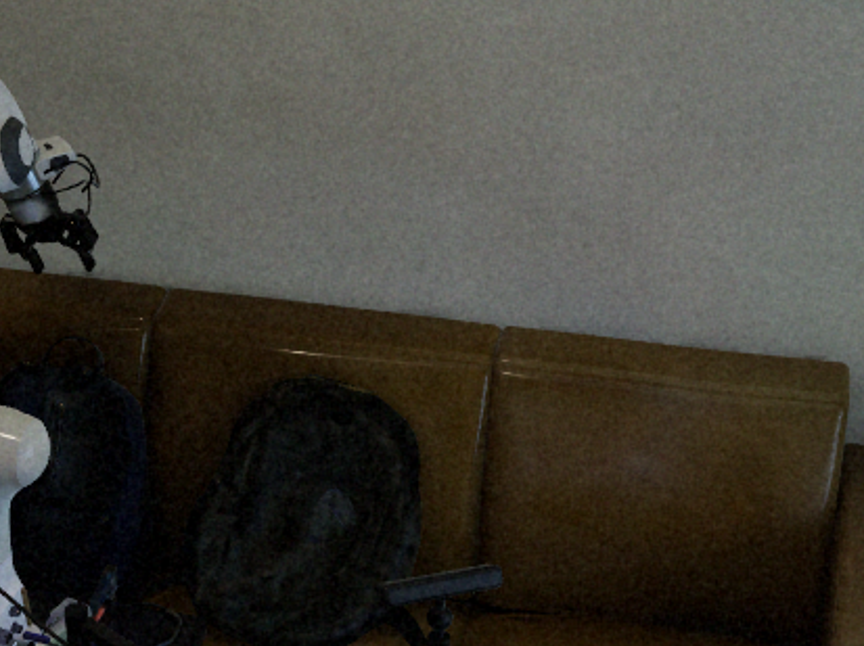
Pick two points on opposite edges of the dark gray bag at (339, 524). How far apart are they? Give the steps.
Real size ≈ 37.1 cm
Edges: (207, 489), (418, 546)
Size in the image = √((418 - 207)² + (546 - 489)²) = 219 px
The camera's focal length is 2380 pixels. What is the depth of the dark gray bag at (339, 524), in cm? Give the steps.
Depth = focal length × real size / size in the image = 2380 × 37.1 / 219 = 403.2 cm
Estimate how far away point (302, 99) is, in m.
3.90
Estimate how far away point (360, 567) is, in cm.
394.1
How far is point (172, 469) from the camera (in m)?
4.10
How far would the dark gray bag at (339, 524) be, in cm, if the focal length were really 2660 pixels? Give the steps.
Depth = focal length × real size / size in the image = 2660 × 37.1 / 219 = 450.6 cm
